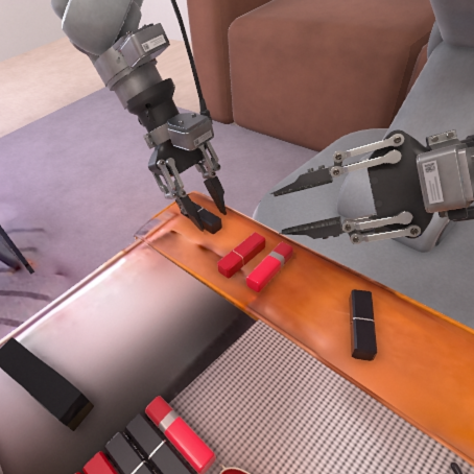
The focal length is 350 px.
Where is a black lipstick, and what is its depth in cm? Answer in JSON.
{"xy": [360, 338], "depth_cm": 35.1}
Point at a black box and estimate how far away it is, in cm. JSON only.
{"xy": [72, 403], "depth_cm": 33.4}
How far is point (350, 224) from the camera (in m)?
0.32
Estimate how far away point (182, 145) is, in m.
0.42
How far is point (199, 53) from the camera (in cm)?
142.4
